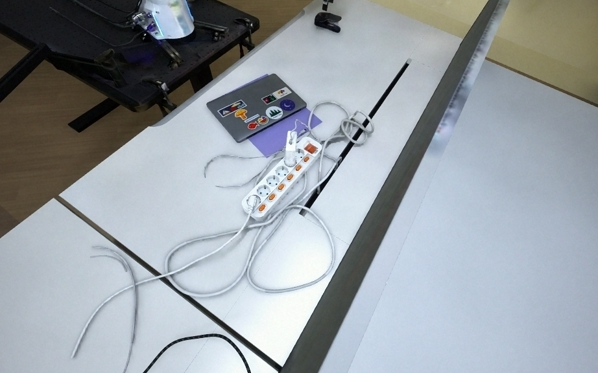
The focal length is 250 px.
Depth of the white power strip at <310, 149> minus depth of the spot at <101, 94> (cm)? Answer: -108.5 centimeters
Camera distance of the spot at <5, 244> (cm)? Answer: 64.4 centimeters
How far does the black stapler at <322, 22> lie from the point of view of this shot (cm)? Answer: 118.5 centimeters
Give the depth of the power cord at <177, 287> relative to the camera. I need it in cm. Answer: 60.8 centimeters
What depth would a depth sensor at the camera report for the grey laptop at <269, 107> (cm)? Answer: 90.6 centimeters
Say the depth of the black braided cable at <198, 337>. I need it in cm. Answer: 54.5 centimeters
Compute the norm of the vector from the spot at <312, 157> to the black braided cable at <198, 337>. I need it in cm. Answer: 55.4 centimeters
